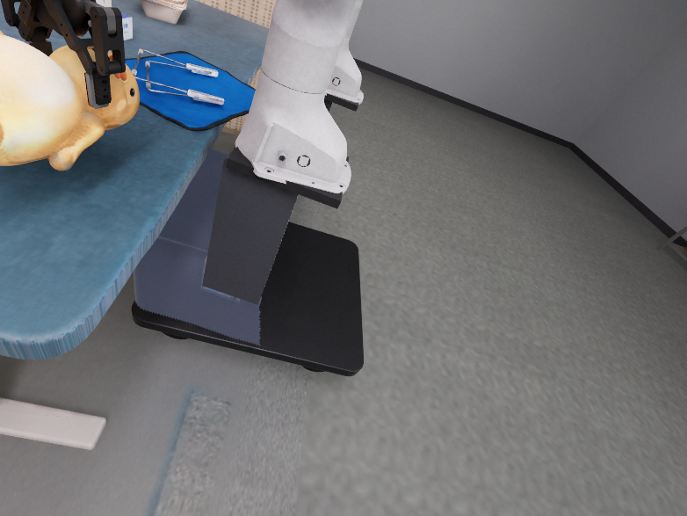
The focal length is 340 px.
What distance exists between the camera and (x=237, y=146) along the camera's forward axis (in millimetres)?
566

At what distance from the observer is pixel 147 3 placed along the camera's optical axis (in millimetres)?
841

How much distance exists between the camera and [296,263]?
1.283m

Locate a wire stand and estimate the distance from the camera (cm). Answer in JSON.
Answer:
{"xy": [197, 94], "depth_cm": 63.0}

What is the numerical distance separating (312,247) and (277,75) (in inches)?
36.77

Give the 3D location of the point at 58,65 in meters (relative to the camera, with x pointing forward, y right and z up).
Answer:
(0.298, -0.292, 0.195)

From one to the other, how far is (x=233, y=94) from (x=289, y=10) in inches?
13.77

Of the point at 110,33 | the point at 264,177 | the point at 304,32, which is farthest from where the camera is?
the point at 264,177

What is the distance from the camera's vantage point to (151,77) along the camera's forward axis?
0.635 m

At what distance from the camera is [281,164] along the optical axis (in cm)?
55.7

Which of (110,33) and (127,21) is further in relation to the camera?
(127,21)

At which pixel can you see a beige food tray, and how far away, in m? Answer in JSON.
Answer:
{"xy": [155, 7], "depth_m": 0.855}

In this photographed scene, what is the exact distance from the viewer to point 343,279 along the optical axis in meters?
1.325

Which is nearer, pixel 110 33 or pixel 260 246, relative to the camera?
pixel 110 33

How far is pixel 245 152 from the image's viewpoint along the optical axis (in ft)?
1.812

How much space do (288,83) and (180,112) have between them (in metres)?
0.255

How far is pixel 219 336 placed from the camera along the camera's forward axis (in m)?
0.967

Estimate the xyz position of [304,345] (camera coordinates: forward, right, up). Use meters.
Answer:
(1.065, -0.141, -0.263)

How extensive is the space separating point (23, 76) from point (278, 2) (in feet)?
1.087
